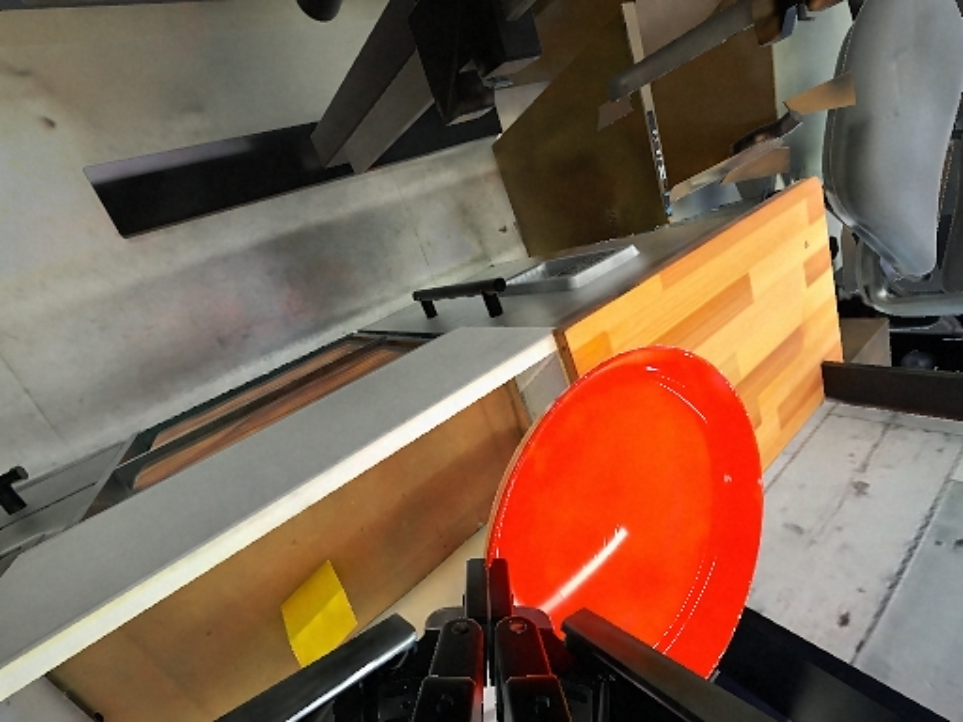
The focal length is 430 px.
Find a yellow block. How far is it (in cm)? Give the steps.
Position in the image: (307, 628)
Endpoints: (286, 629), (347, 598)
Size in pixels = √((347 - 286)² + (629 - 598)²) = 68 px
Real size ≈ 4.1 cm
Distance = focal length × real size / size in pixels = 430 × 4.1 / 68 = 25.9 cm
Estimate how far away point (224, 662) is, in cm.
27.0
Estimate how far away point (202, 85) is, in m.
0.63
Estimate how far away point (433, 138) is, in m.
0.79
